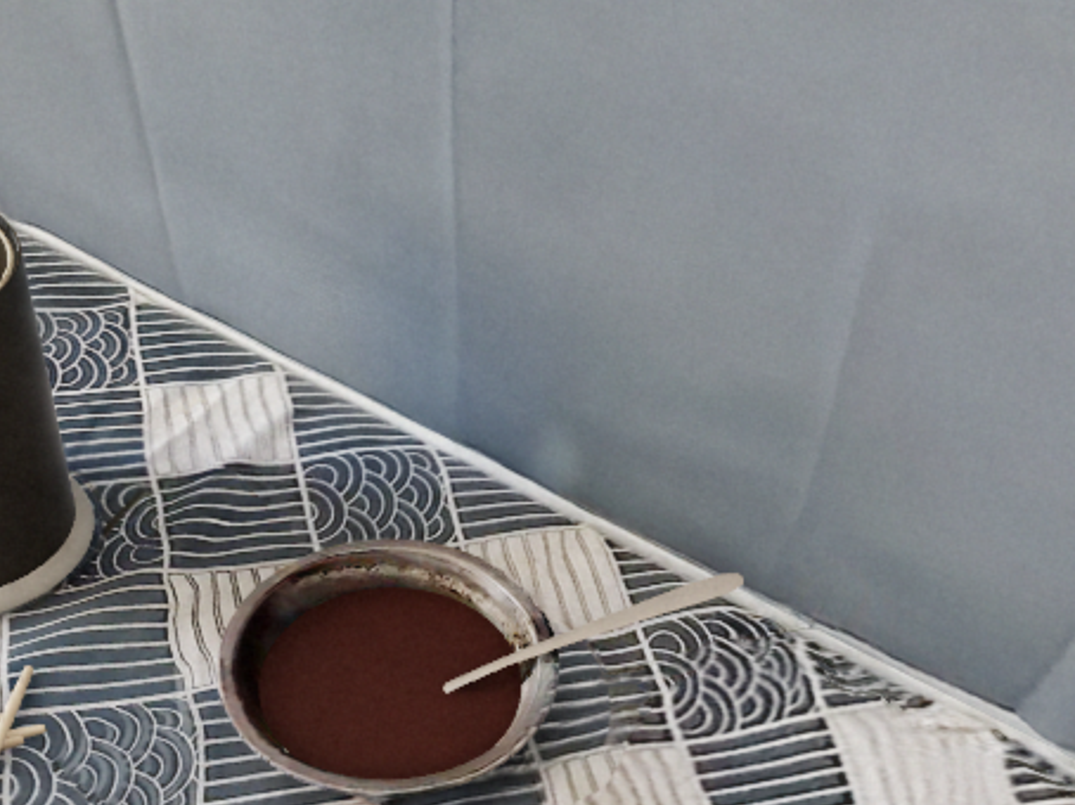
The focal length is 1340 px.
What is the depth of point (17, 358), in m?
0.59
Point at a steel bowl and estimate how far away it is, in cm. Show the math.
Pixel: (363, 675)
Opposite edges: (216, 668), (558, 668)
Size in the image = 558 - 216 = 342 px
True size ≈ 15.4 cm
Distance from the camera = focal length × true size / size in the image = 1340 × 15.4 / 342 = 60.3 cm
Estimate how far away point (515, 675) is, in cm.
65.6
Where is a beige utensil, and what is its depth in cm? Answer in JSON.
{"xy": [628, 616], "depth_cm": 64.5}
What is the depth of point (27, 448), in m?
0.62
